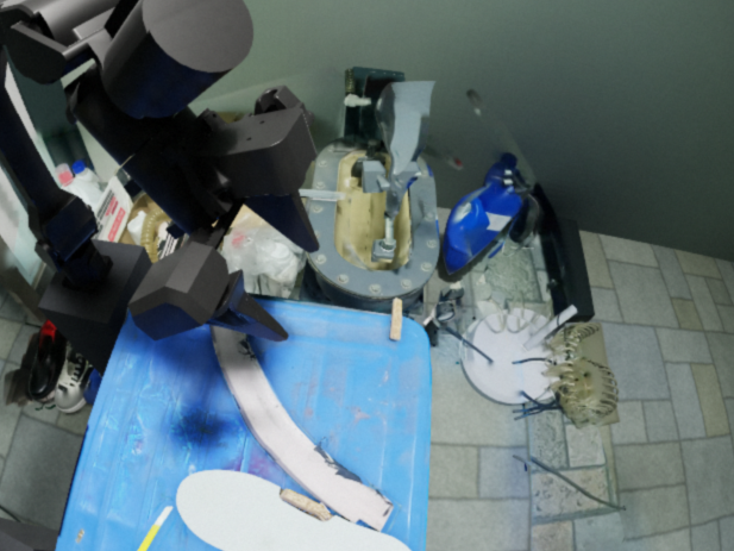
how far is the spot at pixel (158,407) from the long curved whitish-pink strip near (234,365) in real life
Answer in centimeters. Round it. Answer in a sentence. I get 11 centimetres.
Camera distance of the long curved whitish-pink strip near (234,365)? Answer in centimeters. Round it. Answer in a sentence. The camera is 48 centimetres from the long curved whitish-pink strip near (234,365).
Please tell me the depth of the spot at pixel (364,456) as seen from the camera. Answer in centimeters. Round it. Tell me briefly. Maybe 45 centimetres.
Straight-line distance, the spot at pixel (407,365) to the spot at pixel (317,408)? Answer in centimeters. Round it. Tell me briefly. Best guess: 12 centimetres.
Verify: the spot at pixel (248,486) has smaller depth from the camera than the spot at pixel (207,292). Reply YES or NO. NO
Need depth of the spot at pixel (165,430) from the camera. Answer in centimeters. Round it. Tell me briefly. Maybe 44 centimetres.
